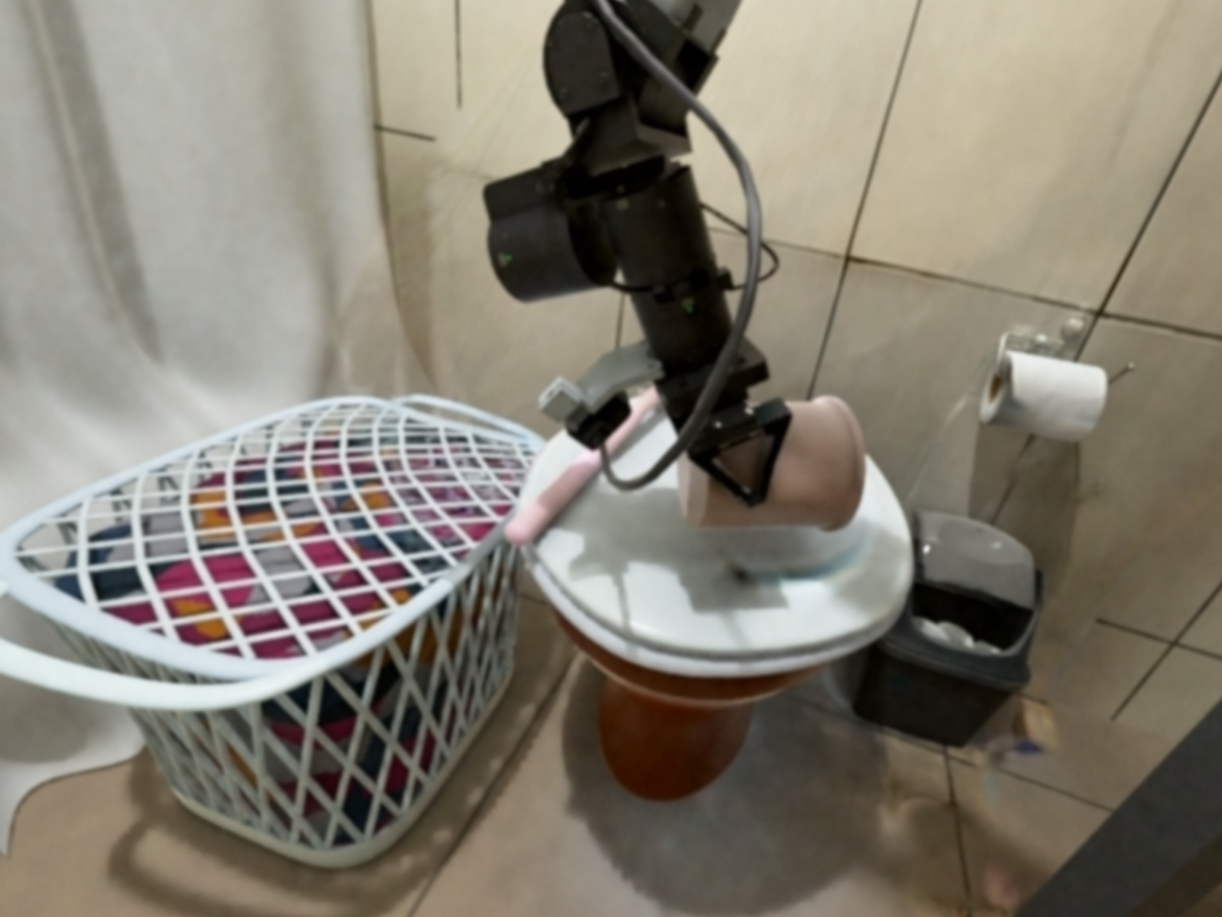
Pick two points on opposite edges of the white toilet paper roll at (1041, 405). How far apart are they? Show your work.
Actual span ≈ 9.0 cm
Endpoints: (1036, 434), (1051, 359)
Span in pixels = √((1051 - 1036)² + (434 - 359)²) = 76 px
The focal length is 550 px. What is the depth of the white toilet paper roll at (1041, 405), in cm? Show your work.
Distance from the camera = focal length × actual span / span in pixels = 550 × 9.0 / 76 = 65.1 cm
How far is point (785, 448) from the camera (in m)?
0.377
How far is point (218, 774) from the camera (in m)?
0.491
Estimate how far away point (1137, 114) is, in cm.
59.5
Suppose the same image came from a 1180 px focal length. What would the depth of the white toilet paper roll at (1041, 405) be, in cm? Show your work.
Distance from the camera = focal length × actual span / span in pixels = 1180 × 9.0 / 76 = 139.7 cm
